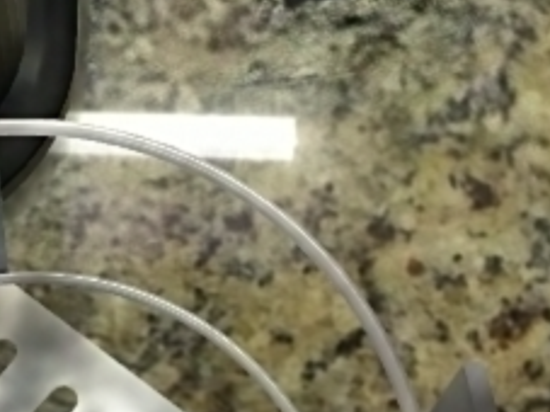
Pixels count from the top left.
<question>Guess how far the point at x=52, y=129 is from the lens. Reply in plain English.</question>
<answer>Roughly 7.9 in.</answer>
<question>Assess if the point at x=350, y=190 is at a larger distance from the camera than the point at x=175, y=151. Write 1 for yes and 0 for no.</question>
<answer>1</answer>
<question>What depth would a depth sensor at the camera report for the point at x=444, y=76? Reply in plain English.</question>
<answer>It's about 15.1 in away.</answer>
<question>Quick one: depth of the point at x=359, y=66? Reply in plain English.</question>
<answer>It's about 15.1 in away.</answer>
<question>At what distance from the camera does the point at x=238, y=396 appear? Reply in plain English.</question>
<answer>Approximately 13.1 in.</answer>
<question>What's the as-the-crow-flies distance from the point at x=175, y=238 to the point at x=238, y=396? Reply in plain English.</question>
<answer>About 2.0 in, straight-line.</answer>
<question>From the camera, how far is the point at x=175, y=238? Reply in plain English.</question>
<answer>13.8 in, roughly.</answer>
